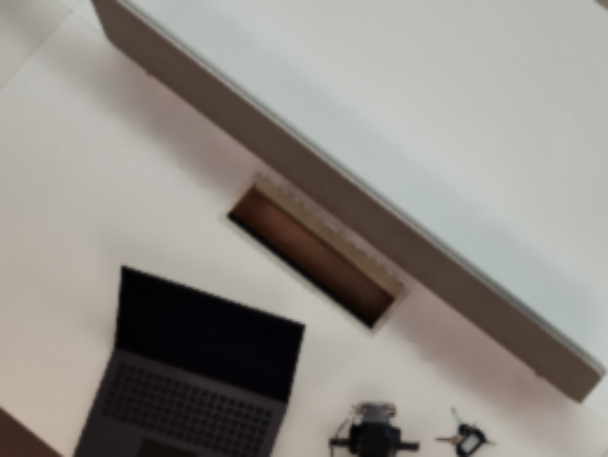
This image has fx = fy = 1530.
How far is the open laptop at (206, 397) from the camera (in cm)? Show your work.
Physical size ≈ 35.3 cm
Edges: (107, 366), (281, 422)
Apparent size = √((281 − 107)² + (422 − 366)²) = 183 px
Depth = focal length × physical size ÷ apparent size = 1530 × 35.3 ÷ 183 = 295.1 cm
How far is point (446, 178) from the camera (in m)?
3.115
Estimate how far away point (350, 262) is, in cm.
308.7
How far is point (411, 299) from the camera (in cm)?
305.9
